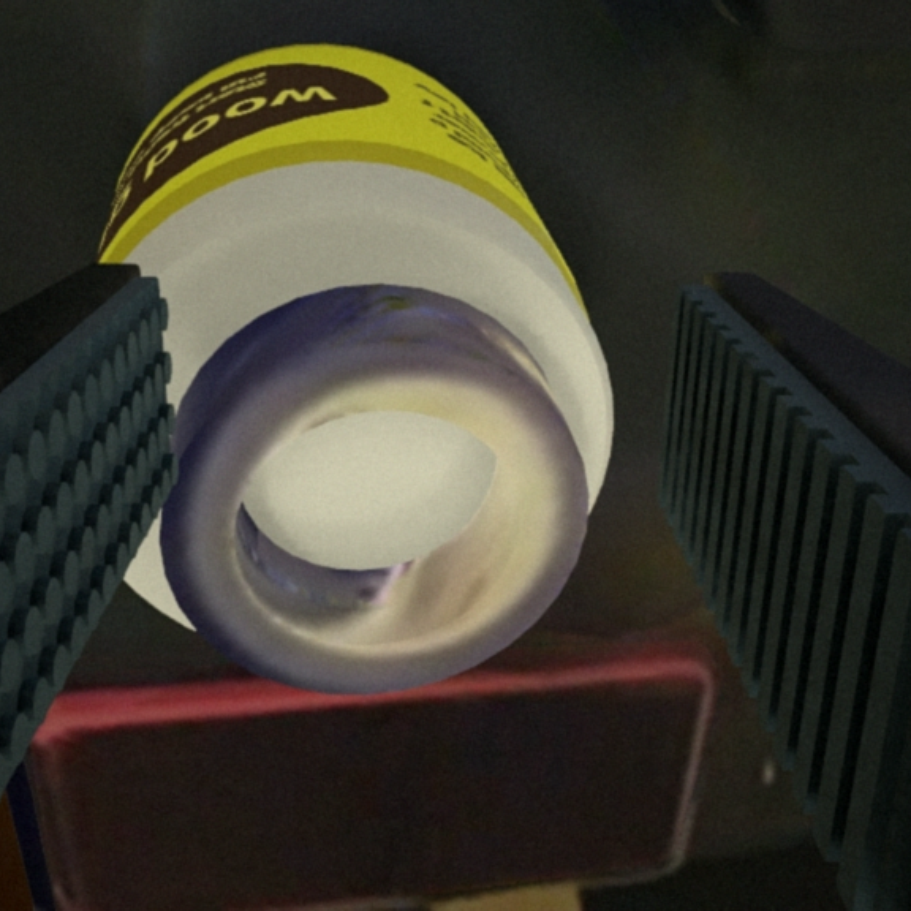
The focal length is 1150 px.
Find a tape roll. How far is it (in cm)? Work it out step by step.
Location: (268, 622)
Opposite edges: (166, 576), (559, 407)
Apparent size = √((559 - 166)² + (576 - 407)²) = 428 px
Actual size ≈ 5.3 cm
Depth = focal length · actual size / apparent size = 1150 · 5.3 / 428 = 14.2 cm
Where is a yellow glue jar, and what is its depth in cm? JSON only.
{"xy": [340, 87], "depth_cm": 17.4}
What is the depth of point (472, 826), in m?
0.30
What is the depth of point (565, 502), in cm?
14.6
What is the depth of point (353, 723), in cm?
27.7
